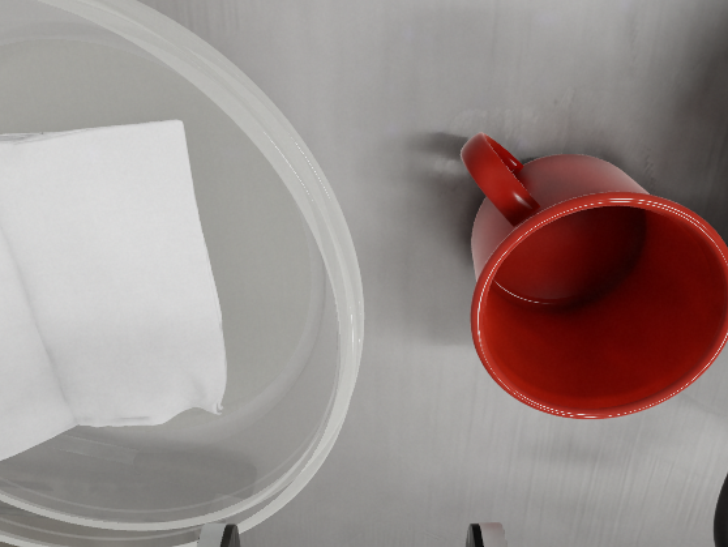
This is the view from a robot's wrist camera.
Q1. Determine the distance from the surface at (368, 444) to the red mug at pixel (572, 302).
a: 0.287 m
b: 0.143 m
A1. b: 0.143 m

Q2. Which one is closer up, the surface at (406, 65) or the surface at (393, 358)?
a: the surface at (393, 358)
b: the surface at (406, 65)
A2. b: the surface at (406, 65)

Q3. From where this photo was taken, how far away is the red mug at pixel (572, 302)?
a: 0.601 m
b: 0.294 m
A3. b: 0.294 m

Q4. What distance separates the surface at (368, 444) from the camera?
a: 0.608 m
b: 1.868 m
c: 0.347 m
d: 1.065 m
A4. c: 0.347 m

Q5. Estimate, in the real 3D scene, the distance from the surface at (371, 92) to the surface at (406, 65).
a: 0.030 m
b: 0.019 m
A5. b: 0.019 m

